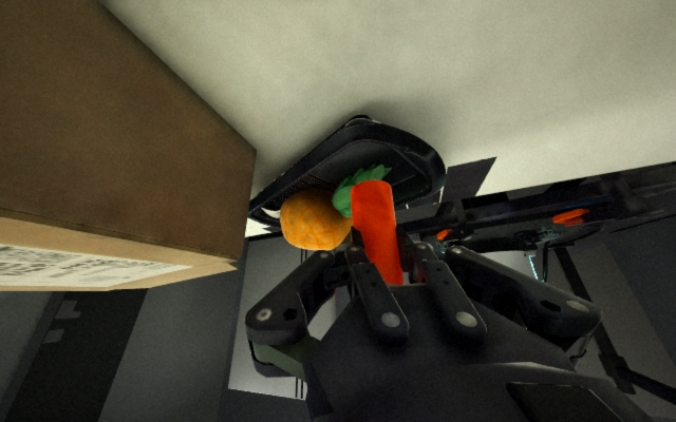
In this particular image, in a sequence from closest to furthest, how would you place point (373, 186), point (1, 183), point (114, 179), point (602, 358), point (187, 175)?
point (1, 183) < point (114, 179) < point (187, 175) < point (373, 186) < point (602, 358)

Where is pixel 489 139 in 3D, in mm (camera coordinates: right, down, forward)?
(148, -70, 196)

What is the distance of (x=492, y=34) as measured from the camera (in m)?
0.116

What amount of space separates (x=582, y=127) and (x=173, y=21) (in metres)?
0.322

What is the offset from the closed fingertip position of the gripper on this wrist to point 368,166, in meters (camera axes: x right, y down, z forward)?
(0.003, -0.071, 0.056)

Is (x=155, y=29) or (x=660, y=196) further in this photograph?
(x=660, y=196)

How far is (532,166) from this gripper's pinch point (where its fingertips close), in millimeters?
227

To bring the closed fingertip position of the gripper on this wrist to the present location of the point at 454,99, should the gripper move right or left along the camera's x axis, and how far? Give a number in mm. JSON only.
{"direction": "right", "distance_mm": 59}

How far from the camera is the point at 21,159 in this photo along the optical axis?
69 millimetres

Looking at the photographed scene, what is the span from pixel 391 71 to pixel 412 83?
19 millimetres

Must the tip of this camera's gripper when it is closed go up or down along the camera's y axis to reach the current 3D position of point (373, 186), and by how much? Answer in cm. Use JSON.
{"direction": "up", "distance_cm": 4.1}

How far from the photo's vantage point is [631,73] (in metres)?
0.140

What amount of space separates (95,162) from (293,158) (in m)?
0.143

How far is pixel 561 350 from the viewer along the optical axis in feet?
0.207

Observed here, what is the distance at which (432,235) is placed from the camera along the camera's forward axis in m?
0.451

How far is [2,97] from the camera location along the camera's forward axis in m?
0.067

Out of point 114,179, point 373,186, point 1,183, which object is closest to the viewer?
point 1,183

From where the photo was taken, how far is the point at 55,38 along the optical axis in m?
0.081

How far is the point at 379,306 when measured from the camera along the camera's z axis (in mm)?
74

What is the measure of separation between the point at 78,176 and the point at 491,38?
8.52 inches

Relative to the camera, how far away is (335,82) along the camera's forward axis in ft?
0.457

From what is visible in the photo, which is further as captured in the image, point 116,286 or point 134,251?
point 116,286

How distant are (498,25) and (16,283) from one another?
13.14 inches

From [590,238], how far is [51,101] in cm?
99.3

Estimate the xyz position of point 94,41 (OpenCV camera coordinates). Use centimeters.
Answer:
(-11.3, -7.9, 9.3)

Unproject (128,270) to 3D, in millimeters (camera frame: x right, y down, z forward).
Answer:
(-143, 41, 137)

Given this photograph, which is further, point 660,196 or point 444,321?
point 660,196
